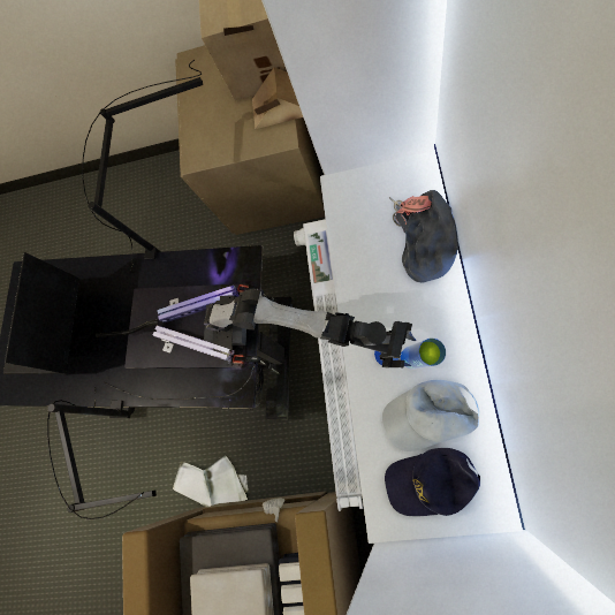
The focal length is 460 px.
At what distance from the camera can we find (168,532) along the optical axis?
5.548 feet

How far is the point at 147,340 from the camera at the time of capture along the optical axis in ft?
5.548

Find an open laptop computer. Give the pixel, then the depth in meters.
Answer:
[48, 286], 1.587 meters

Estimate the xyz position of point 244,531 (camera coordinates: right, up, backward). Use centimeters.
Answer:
(-23.0, -82.1, -165.3)

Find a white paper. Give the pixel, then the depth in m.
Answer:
(219,486), 2.239 m

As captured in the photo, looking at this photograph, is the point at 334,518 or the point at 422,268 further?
the point at 334,518

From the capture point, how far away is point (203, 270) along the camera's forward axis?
1737mm

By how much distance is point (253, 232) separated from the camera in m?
2.583

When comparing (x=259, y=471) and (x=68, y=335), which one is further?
(x=259, y=471)

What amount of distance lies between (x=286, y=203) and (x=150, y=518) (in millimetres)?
1726

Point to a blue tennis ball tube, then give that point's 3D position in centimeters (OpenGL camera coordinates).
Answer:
(409, 355), at (29.4, -13.8, -131.3)

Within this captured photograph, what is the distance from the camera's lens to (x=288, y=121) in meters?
1.948

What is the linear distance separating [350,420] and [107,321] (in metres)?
0.994

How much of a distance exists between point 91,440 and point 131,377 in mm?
1056

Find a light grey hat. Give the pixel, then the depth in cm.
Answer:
(415,416), 134.7 cm

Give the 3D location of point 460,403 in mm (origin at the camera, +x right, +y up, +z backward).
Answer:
(456, -288, -1352)

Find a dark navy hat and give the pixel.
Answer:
[435, 477]

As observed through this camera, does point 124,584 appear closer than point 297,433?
Yes

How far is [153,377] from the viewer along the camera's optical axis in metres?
1.663

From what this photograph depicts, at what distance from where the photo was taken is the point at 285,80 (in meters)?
1.874

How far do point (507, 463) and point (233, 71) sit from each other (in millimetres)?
1744

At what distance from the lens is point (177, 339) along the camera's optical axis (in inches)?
64.16
